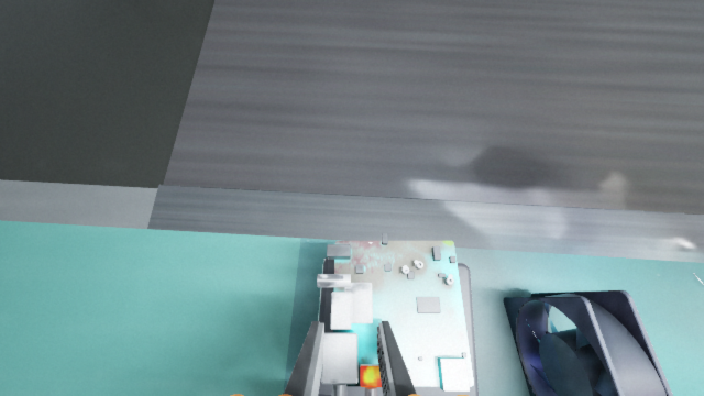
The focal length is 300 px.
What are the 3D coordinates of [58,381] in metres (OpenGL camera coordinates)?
(-0.325, -0.203, -0.328)

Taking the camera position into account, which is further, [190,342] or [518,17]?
[518,17]

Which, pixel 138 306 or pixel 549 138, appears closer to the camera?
pixel 138 306

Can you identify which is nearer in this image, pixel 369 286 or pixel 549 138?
pixel 369 286

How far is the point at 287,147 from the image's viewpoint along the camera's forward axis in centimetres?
42.8

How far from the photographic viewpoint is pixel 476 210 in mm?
389

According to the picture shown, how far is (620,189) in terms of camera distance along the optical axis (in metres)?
0.406

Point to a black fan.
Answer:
[558,366]

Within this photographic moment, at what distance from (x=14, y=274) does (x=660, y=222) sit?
2.681 feet

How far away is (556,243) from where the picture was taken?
37.6 centimetres

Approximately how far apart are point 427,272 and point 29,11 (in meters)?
0.780

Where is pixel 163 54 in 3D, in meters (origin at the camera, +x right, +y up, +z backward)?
(-0.307, 0.234, -0.483)

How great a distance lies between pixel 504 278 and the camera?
1.190 ft

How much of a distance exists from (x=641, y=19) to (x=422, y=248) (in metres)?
0.628

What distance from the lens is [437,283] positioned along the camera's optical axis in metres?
0.208

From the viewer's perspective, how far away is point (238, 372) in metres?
0.331

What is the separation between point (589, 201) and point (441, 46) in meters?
0.319

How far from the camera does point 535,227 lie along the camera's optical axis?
383mm
